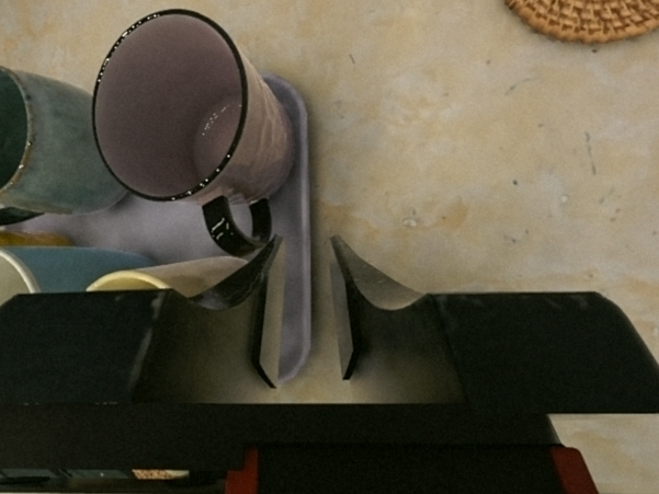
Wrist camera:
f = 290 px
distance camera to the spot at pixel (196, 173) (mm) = 207
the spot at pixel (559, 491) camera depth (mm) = 28
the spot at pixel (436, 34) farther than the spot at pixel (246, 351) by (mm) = 118
